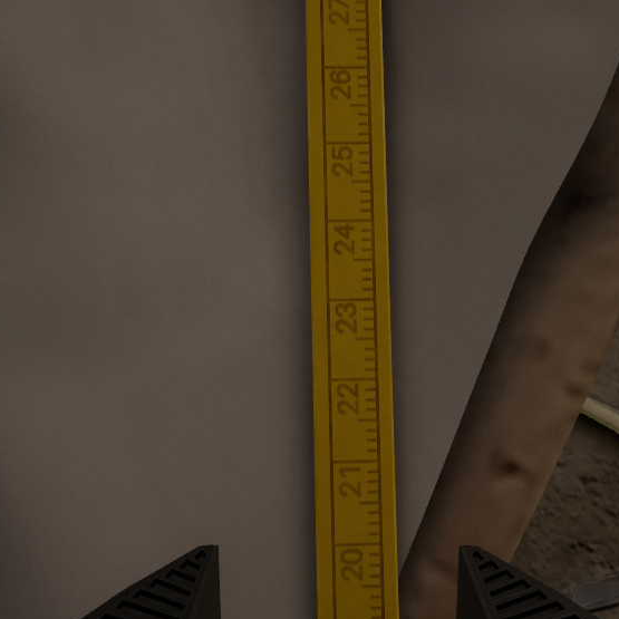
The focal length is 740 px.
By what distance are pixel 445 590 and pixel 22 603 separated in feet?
0.443

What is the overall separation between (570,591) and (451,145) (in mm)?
819

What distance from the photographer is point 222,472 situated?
236mm

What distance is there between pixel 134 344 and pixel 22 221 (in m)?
0.054

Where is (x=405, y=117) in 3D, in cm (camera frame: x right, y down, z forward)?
(3.2, -6.5, 25.1)

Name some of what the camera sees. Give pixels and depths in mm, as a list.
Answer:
- yellow ruler [358, 228]: 239 mm

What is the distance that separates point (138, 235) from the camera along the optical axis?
0.814 feet

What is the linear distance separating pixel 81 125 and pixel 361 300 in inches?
4.36

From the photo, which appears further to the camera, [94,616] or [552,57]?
[552,57]

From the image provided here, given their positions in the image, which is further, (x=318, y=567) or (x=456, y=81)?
(x=456, y=81)

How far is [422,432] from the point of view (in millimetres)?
235

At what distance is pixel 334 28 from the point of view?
24.8cm

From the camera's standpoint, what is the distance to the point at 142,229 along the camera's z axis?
249 mm

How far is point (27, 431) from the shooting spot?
0.234 m

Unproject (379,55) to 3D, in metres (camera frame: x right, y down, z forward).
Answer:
(0.023, -0.084, 0.247)

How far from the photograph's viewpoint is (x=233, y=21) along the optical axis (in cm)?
27.5

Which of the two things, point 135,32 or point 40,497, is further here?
point 135,32

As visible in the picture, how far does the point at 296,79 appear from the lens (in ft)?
0.872
